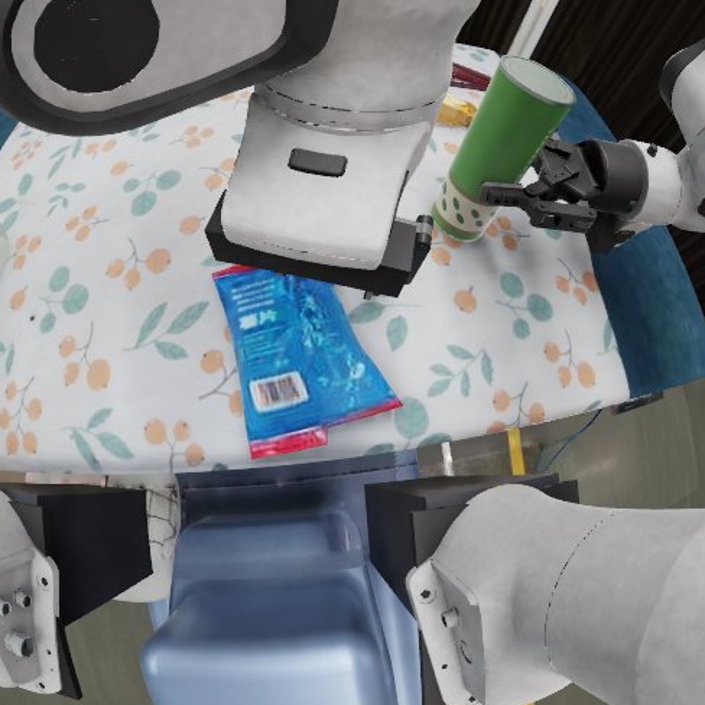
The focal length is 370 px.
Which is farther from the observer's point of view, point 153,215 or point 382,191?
point 153,215

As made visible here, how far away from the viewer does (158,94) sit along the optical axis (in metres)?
0.07

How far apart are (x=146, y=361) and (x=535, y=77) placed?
1.298 feet

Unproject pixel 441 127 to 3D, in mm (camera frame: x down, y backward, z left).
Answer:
(-308, -437, -120)

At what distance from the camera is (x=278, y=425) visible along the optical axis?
0.911 feet

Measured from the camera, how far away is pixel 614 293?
1.275 feet

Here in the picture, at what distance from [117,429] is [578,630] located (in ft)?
1.15

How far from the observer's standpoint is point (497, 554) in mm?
206

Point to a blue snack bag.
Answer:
(331, 370)

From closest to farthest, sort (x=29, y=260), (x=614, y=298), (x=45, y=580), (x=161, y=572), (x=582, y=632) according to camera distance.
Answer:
(x=582, y=632) < (x=45, y=580) < (x=29, y=260) < (x=614, y=298) < (x=161, y=572)

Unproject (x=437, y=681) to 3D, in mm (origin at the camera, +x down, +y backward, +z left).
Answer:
(285, -228, -71)

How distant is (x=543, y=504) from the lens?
8.95 inches

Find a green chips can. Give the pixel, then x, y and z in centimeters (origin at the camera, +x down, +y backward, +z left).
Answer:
(529, 110), at (-17.4, -20.8, -12.7)

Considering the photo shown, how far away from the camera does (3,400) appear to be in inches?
10.22

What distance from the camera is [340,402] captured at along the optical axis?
0.28m

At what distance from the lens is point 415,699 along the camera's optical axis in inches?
19.28

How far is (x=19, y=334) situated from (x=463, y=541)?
0.46m

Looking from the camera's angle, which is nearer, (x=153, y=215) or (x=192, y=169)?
(x=153, y=215)

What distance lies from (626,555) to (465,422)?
200mm
